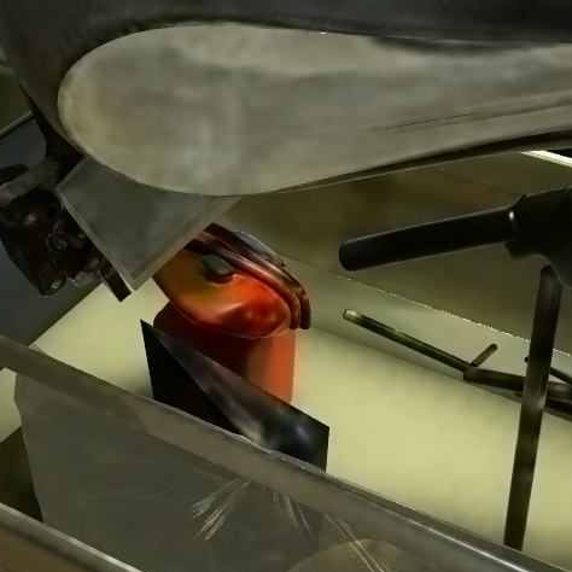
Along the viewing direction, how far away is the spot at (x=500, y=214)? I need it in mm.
474 millimeters
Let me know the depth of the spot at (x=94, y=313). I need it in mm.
743 millimeters
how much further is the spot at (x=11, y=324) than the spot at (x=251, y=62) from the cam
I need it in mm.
475 millimeters
